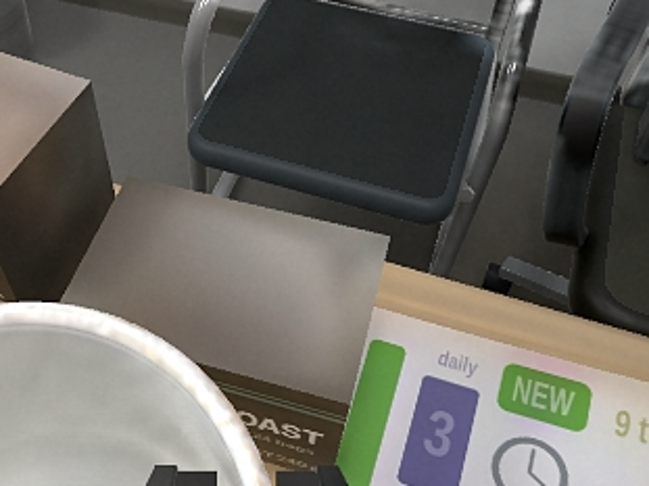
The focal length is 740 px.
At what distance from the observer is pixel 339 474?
0.452 feet

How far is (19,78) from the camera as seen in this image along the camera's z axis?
14.53 inches

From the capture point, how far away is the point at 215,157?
3.686ft

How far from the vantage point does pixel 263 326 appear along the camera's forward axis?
1.166 feet

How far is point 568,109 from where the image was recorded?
87.7 cm

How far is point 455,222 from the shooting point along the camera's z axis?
1226 mm

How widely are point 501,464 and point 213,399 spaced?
339 millimetres

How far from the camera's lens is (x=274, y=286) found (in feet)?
1.213

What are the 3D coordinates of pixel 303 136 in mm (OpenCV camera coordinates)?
(-37, -164, 1147)

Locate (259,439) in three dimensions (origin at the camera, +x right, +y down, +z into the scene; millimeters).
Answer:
(-36, 104, 392)

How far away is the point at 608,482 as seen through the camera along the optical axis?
428 mm

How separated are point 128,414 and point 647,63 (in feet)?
3.536

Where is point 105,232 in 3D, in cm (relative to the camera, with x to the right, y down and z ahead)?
(-11.6, -0.6, 38.0)

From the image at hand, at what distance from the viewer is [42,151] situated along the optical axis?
350 mm

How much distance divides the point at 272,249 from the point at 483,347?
0.164 meters
